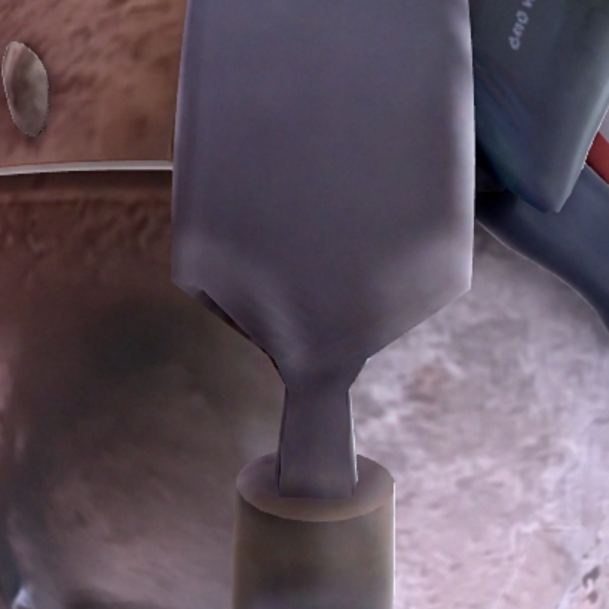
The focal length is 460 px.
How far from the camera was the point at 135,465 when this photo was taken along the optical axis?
20.0 cm

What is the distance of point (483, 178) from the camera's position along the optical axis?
0.138 metres

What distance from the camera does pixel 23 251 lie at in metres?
0.186

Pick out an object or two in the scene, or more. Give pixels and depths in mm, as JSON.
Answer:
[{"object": "reddish-brown wooden block", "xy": [126, 43], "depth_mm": 143}, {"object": "wide chisel", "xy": [366, 208], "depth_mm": 57}, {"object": "small grey-beige chip", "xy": [27, 69], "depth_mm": 140}]

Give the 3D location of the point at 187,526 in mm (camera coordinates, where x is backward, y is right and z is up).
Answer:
(-205, -60, -110)

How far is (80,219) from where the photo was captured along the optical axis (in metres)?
0.183

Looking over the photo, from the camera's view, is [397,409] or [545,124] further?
[397,409]

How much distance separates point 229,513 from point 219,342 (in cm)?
8.5

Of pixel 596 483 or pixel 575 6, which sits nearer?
pixel 575 6

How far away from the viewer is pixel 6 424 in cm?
20.0

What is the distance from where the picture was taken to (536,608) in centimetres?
21.1

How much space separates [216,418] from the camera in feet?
0.640

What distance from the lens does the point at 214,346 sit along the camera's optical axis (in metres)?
0.190

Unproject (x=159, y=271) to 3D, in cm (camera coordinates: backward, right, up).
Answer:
(-18.6, -6.1, 1.5)

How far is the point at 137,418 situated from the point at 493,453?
0.168 meters

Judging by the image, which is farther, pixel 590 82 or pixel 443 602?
pixel 443 602

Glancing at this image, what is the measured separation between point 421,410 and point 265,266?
154mm

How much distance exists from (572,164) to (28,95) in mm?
194
